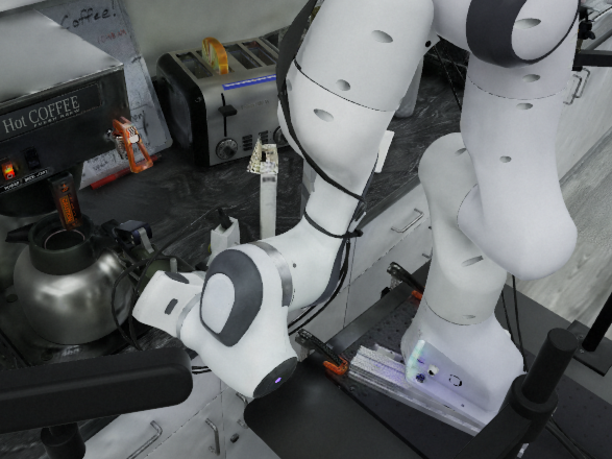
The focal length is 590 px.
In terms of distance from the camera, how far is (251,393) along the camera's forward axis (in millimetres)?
670

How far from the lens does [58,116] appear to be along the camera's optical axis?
66.1 centimetres

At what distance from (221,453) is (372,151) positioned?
2.914 feet

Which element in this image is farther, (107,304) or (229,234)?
(107,304)

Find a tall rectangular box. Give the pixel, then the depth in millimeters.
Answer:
(267, 168), 1025 millimeters

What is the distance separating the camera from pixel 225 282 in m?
0.642

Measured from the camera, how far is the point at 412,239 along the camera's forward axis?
153.1cm

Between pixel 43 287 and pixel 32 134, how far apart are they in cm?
26.0

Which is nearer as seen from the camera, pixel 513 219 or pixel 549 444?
pixel 513 219

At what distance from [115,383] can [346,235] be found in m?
0.393

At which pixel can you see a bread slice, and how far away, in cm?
(215, 51), 123.9 cm

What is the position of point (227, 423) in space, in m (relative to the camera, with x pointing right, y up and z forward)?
(-0.159, -0.394, 1.193)

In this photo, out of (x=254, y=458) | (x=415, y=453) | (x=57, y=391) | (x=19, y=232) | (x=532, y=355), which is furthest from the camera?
(x=254, y=458)

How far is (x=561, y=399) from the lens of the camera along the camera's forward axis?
1010 millimetres

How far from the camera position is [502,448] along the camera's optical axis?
0.480 m

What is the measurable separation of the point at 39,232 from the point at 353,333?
0.584 m

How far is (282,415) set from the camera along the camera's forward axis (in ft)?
3.228

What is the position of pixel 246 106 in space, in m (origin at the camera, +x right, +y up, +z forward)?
(-0.126, 0.260, 1.244)

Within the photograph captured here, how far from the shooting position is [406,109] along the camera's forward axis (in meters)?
1.497
